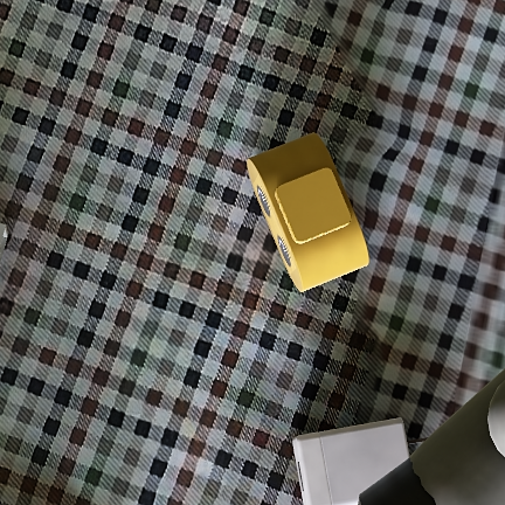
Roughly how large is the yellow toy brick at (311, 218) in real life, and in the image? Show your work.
Real size ≈ 6.4 cm
Endpoints: (280, 145), (336, 278)
Size in the image = √((336 - 280)² + (278 - 145)²) = 144 px
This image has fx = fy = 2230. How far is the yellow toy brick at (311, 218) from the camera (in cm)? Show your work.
Distance from the camera = focal length · real size / size in the image = 2230 · 6.4 / 144 = 99.1 cm
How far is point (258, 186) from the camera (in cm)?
99.7
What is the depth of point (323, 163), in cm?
98.3
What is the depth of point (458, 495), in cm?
65.8
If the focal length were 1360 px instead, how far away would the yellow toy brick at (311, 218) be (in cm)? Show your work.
Distance from the camera = focal length · real size / size in the image = 1360 · 6.4 / 144 = 60.4 cm
